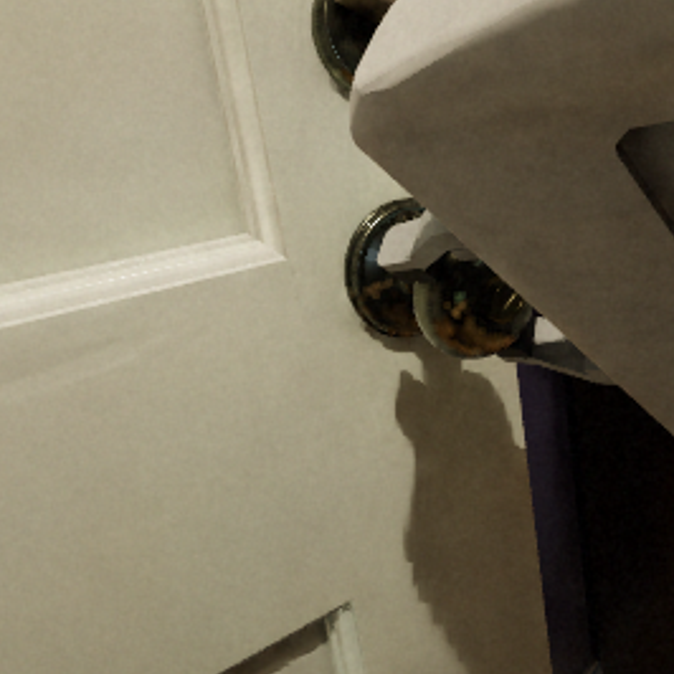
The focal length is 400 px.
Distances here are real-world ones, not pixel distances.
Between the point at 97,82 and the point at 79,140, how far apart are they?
0.025 metres

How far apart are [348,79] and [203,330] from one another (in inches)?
4.91

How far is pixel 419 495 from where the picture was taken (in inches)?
9.65

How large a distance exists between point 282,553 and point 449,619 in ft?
0.390

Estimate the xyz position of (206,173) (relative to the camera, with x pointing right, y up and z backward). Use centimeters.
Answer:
(-6.0, 7.8, -16.1)

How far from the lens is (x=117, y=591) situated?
0.193 meters

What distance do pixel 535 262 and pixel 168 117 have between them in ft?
0.498

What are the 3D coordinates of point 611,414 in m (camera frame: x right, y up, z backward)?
(0.369, -0.075, -0.620)

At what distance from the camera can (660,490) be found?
0.618 meters

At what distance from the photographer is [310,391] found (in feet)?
0.653

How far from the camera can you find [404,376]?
0.218 m

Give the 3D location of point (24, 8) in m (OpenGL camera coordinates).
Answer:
(-0.120, 0.126, -0.115)

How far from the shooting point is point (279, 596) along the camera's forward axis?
227 mm

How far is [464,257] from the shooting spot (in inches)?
4.46

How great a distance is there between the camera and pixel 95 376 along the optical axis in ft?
0.520

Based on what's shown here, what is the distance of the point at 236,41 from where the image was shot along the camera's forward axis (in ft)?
0.445

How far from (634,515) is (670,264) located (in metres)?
0.716
